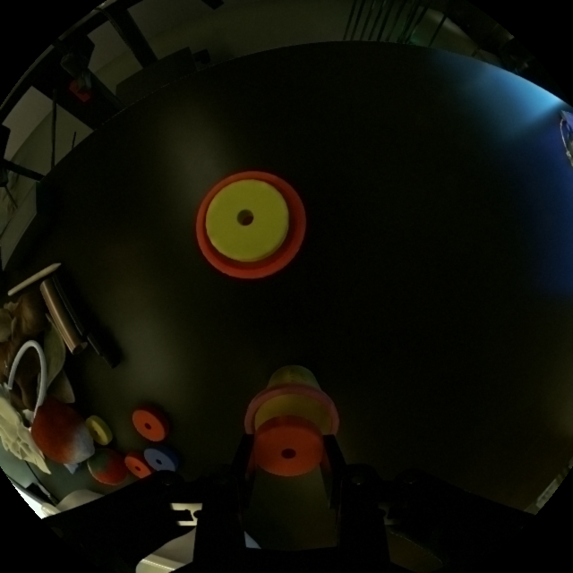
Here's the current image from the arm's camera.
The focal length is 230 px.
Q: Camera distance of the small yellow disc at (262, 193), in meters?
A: ~0.095 m
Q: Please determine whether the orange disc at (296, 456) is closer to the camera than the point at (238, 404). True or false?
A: True
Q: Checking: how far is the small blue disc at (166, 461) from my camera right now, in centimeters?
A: ~16.2 cm
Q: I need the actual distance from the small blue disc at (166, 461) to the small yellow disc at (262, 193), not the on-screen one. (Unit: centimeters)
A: ~24.7 cm
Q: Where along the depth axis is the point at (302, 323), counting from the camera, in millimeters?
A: ~168 mm
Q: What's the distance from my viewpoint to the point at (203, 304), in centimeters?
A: ~16.8 cm
